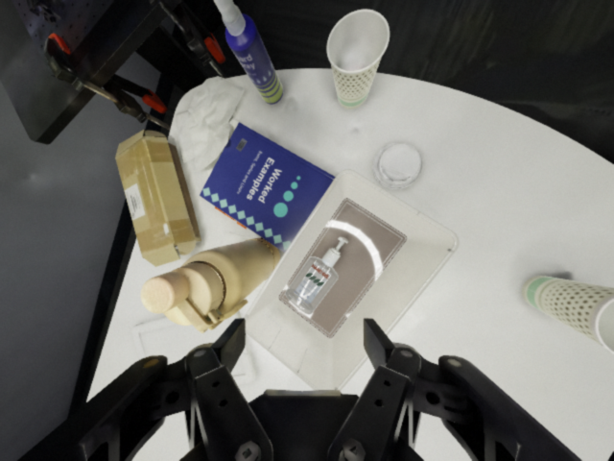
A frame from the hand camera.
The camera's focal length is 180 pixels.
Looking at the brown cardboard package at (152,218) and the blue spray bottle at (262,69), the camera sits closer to the blue spray bottle.
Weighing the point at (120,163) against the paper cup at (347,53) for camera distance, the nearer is the paper cup at (347,53).
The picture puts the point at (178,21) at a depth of 31.5 cm.
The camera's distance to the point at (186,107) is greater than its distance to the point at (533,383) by 11.6 cm.
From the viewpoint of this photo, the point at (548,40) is 87.3 cm away.
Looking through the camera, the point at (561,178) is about 31.5 cm away.
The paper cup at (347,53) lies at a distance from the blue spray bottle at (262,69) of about 15.4 cm.
